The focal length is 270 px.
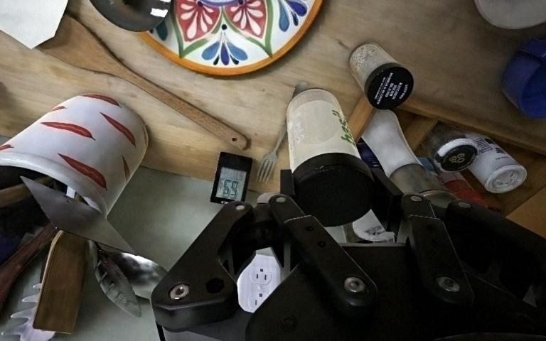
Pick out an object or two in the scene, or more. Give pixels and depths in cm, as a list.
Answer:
- wooden turner [59, 305]: 25.1 cm
- wooden spoon [78, 46]: 35.9 cm
- slotted metal spoon [102, 261]: 28.8 cm

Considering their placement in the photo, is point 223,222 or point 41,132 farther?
point 41,132

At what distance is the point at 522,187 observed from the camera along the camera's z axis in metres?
0.487

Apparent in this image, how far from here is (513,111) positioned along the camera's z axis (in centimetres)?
42.5

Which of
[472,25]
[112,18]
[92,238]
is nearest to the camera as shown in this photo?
[92,238]

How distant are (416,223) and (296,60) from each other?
1.082 ft

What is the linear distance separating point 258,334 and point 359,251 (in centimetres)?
4.6

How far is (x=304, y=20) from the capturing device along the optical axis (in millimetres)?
329

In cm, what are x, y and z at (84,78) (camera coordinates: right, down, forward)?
(-28.0, -13.6, 39.3)

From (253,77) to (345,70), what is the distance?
0.134 m

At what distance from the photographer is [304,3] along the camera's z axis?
31.8cm

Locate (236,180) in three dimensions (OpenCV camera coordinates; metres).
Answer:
(-0.063, 0.017, 0.459)

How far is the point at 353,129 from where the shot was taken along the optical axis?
40.9cm

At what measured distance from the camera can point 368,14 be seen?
340mm

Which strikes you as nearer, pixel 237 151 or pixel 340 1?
pixel 340 1

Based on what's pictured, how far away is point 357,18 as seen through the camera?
34.2cm

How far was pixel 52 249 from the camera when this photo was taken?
254 millimetres

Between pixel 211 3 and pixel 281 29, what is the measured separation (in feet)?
0.301
